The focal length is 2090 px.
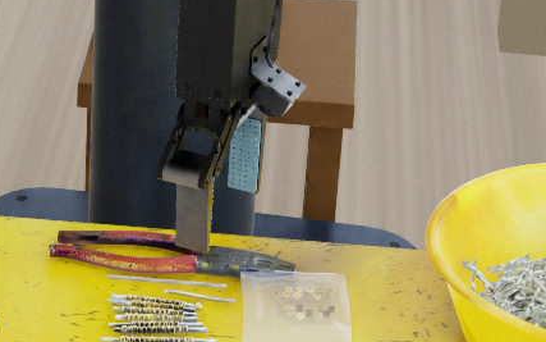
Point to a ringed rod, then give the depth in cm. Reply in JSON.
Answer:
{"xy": [157, 340], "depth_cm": 160.3}

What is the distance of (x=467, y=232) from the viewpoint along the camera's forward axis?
5.509 feet

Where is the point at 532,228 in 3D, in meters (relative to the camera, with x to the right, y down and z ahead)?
(0.213, 0.047, 1.719)

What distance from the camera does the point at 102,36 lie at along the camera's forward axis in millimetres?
1841

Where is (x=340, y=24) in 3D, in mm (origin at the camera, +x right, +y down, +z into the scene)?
(79, -169, 2424)

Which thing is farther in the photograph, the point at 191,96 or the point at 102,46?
the point at 102,46

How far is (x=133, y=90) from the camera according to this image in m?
1.833

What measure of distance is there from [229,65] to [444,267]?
0.281 meters

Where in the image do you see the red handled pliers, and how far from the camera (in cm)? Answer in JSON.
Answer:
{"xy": [223, 260], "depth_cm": 170.1}

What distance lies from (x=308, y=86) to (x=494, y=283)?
0.638 metres

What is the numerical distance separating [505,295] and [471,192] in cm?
9.1

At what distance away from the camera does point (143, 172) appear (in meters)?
1.866

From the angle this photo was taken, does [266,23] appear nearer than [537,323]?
Yes

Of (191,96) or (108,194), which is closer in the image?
(191,96)

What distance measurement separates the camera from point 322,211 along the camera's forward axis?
2.320 m

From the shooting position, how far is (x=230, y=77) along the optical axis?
138.4 cm

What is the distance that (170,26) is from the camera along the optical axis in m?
1.794

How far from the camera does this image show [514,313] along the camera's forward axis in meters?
1.621

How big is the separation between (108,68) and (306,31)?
0.590 m
